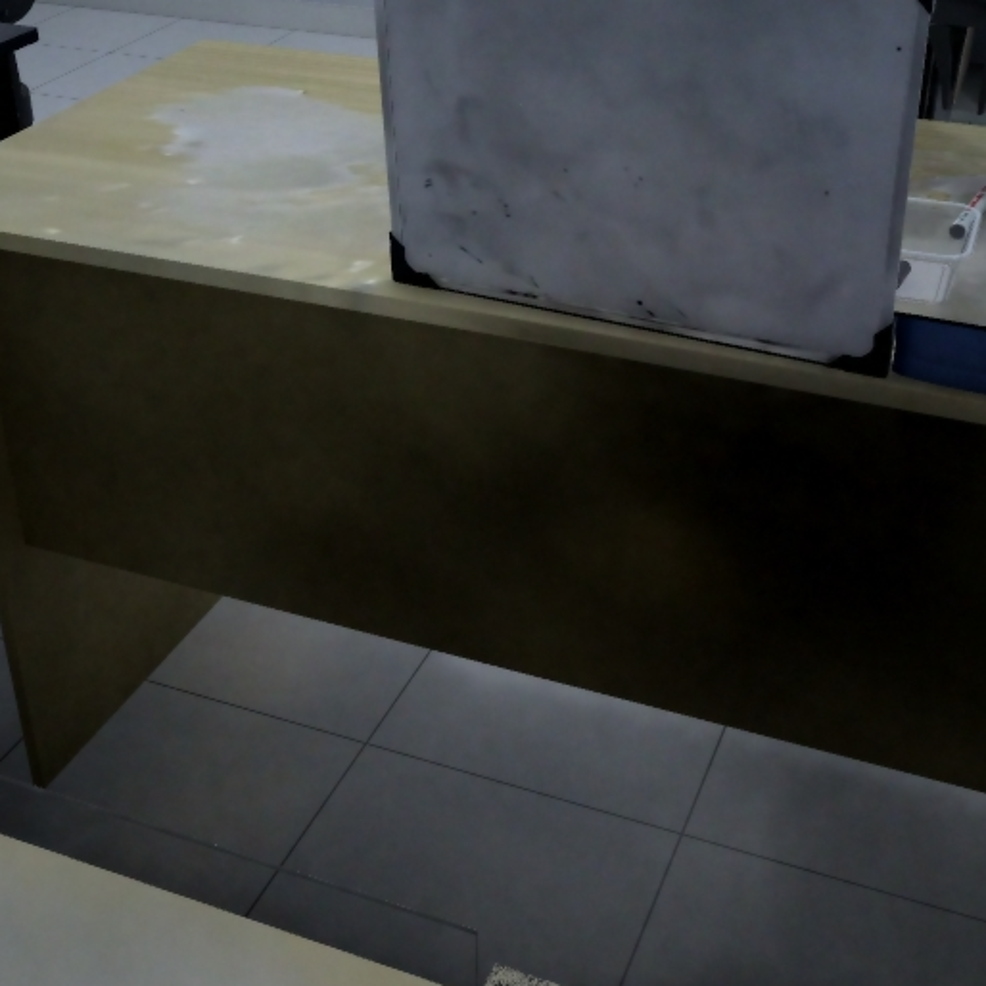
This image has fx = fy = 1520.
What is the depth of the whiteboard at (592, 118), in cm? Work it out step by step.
Real span ≈ 39.8 cm
Edge pixels: (382, 92), (912, 158)
Span in pixels = √((912 − 382)² + (158 − 92)²) = 534 px
Distance = focal length × real span ÷ span in pixels = 1520 × 39.8 ÷ 534 = 113.3 cm
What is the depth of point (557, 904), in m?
1.647
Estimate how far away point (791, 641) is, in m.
1.332
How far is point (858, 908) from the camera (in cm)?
163.6
